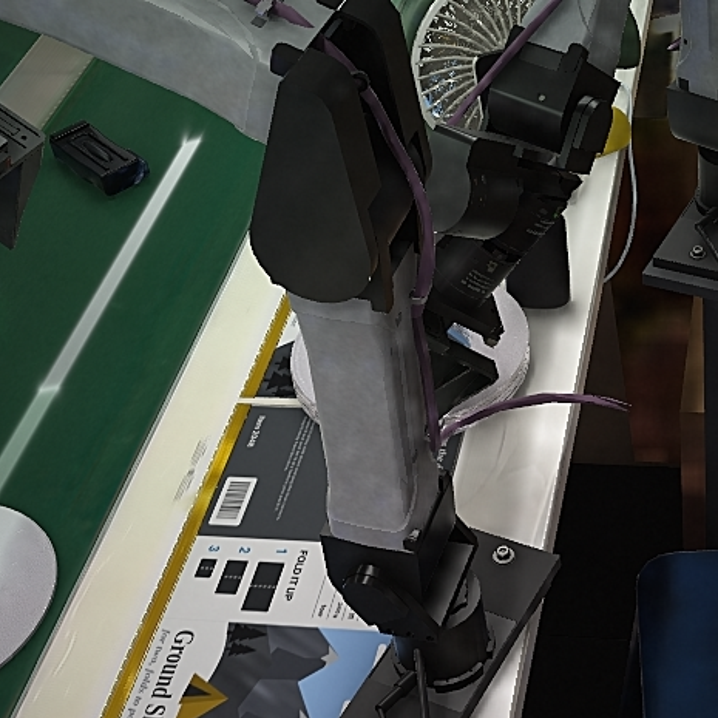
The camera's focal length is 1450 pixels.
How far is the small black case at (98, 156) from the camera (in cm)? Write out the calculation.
Physical size ≈ 5.0 cm
Endpoints: (83, 179), (109, 140)
Apparent size = √((109 - 83)² + (179 - 140)²) = 47 px
Distance from the camera = focal length × physical size / apparent size = 1450 × 5.0 / 47 = 154.3 cm
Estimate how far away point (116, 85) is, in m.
1.630
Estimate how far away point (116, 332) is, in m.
1.296
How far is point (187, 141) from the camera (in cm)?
153.0
